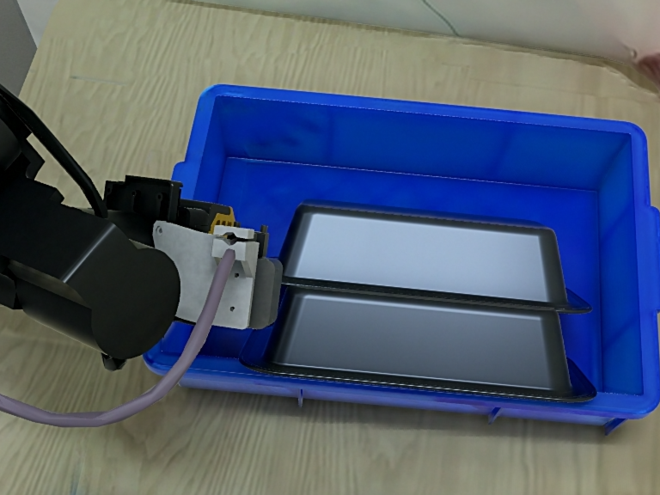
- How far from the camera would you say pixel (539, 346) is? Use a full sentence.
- From the look of it, pixel (539, 346) is 59.5 cm from the camera.
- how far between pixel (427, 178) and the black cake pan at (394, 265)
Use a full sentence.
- The segment joining pixel (427, 178) and the black cake pan at (394, 265) has a length of 18.2 cm.
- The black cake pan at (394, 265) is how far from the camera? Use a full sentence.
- The photo places the black cake pan at (394, 265) at a depth of 62.3 cm.
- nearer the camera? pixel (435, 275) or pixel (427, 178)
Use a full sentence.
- Of pixel (435, 275) and pixel (427, 178), nearest the camera position is pixel (435, 275).
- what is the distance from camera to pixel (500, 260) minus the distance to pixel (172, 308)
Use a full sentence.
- With pixel (172, 308) set to zero depth, pixel (500, 260) sits at 17.7 cm.
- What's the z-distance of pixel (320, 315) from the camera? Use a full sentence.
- In this image, the depth of pixel (320, 315) is roughly 59.9 cm.
